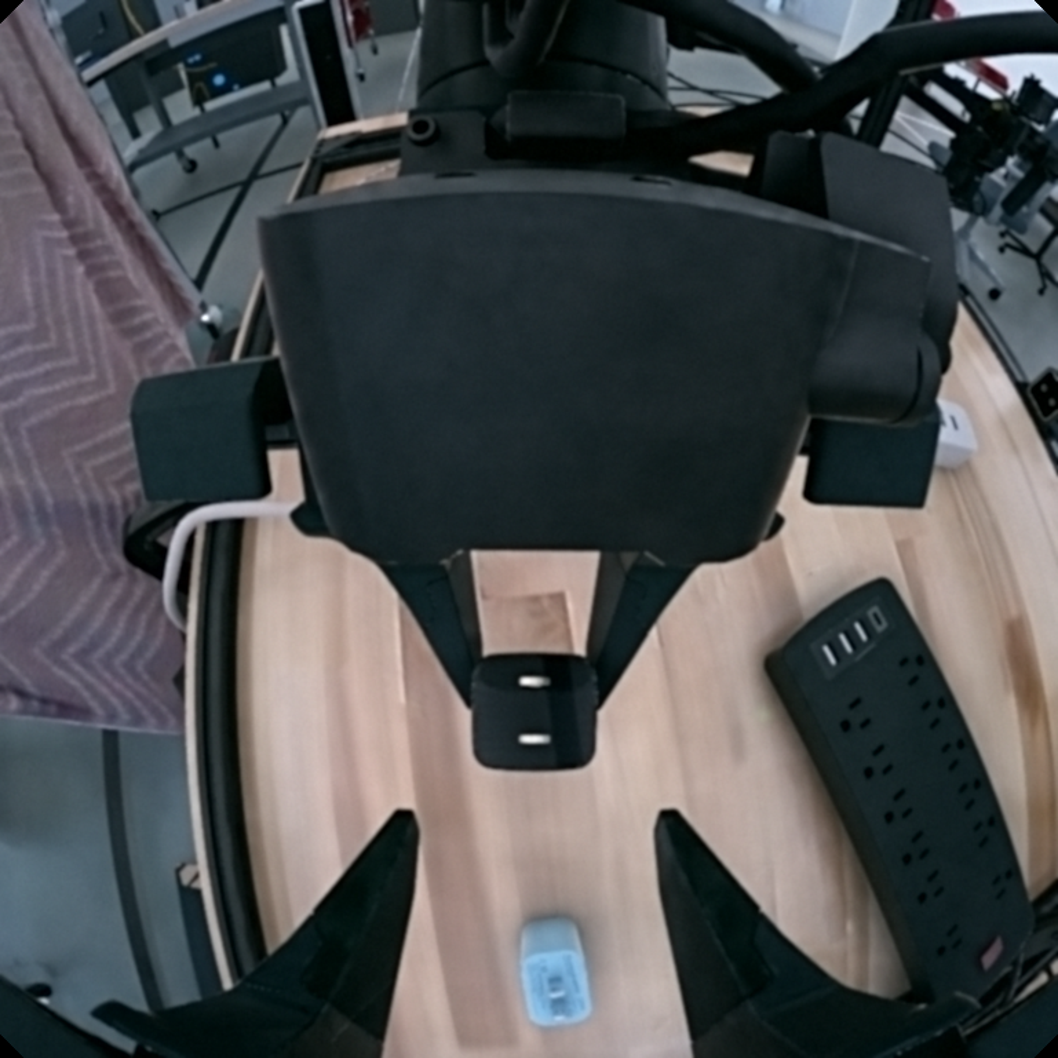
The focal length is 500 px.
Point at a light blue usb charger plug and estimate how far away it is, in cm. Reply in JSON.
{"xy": [558, 998], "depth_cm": 15.4}
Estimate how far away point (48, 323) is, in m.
0.490
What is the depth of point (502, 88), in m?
0.064
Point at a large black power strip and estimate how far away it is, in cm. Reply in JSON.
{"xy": [942, 880], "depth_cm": 16.0}
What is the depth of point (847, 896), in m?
0.197
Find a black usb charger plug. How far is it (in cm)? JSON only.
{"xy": [531, 692], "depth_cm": 12.0}
